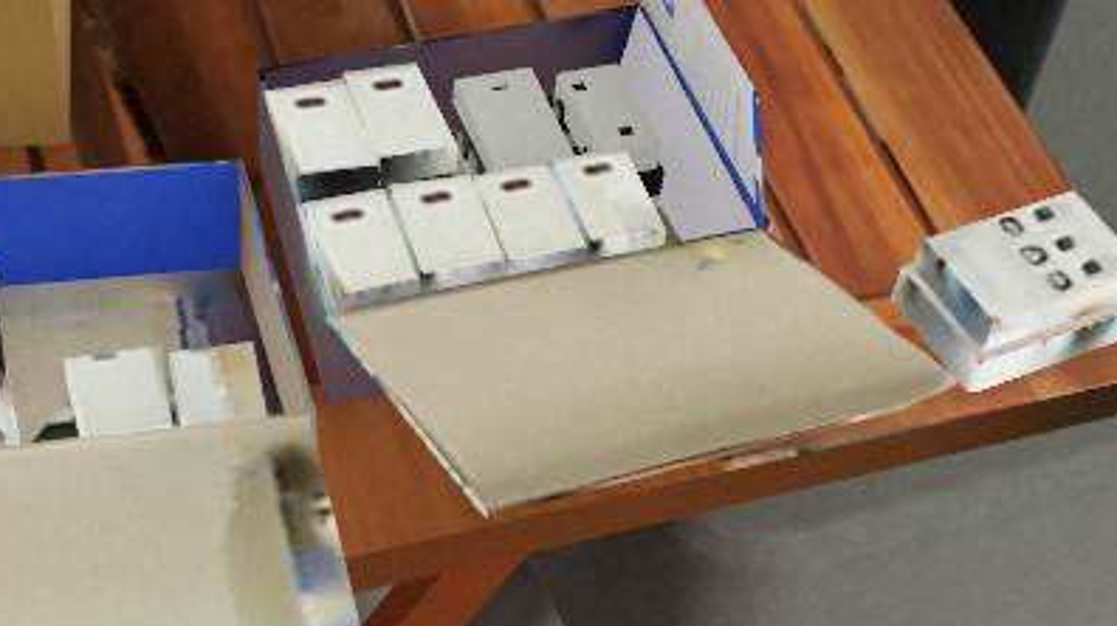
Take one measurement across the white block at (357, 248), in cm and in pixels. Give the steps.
Real size ≈ 2.4 cm
Endpoints: (319, 260), (399, 236)
Size in the image = √((399 − 319)² + (260 − 236)²) = 84 px
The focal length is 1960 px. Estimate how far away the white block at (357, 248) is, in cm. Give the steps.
Distance from the camera = focal length × real size / size in the image = 1960 × 2.4 / 84 = 56.0 cm
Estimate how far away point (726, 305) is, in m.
0.526
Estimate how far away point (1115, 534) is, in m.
1.048
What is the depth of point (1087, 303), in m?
0.591
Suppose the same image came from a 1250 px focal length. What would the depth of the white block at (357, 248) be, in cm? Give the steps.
Distance from the camera = focal length × real size / size in the image = 1250 × 2.4 / 84 = 35.7 cm
